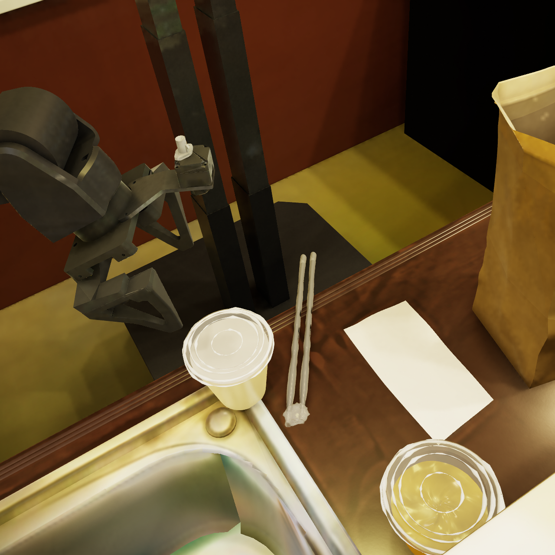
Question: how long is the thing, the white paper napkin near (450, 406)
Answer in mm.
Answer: 156

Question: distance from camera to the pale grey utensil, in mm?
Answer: 563

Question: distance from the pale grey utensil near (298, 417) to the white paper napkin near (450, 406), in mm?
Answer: 151

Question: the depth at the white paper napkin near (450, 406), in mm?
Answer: 556

